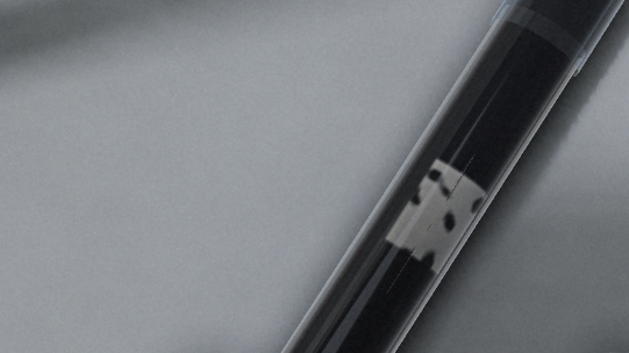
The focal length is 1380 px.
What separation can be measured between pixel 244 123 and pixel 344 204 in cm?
1.3

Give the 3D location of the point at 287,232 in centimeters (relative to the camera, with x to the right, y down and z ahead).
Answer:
(-0.3, 0.6, 14.3)

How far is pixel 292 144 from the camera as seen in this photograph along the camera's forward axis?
5.66 inches

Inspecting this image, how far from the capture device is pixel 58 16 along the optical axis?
145 millimetres

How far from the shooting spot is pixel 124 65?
144 millimetres

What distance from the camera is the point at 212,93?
5.68 inches

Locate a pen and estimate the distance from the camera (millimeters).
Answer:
[343, 325], 132 millimeters

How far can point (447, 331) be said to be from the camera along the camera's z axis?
14.2 centimetres

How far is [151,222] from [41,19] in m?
0.024

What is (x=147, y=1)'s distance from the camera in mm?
145

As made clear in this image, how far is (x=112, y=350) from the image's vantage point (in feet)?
0.463

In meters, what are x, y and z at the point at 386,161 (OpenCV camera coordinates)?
(0.007, -0.002, 0.144)

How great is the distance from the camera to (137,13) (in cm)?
14.5

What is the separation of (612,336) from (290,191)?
0.037m
